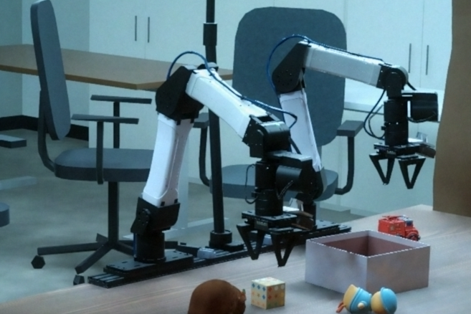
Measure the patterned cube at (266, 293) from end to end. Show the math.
Physical size ≈ 6.9 cm
Edges: (250, 293), (285, 293)
Apparent size = 285 − 250 = 35 px
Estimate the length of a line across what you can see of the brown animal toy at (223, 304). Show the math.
Physical size ≈ 11.2 cm
Edges: (190, 297), (245, 310)
Apparent size = √((245 − 190)² + (310 − 297)²) = 57 px
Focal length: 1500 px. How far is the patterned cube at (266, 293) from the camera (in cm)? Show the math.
Depth = focal length × physical size ÷ apparent size = 1500 × 6.9 ÷ 35 = 295.7 cm
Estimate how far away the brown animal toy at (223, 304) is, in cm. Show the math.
Depth = focal length × physical size ÷ apparent size = 1500 × 11.2 ÷ 57 = 294.7 cm
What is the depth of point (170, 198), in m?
3.173
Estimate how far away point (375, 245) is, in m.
3.308
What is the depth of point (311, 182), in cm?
292.5
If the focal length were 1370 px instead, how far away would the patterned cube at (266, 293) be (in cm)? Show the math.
Depth = focal length × physical size ÷ apparent size = 1370 × 6.9 ÷ 35 = 270.1 cm
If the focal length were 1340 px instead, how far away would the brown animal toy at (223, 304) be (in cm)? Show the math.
Depth = focal length × physical size ÷ apparent size = 1340 × 11.2 ÷ 57 = 263.3 cm
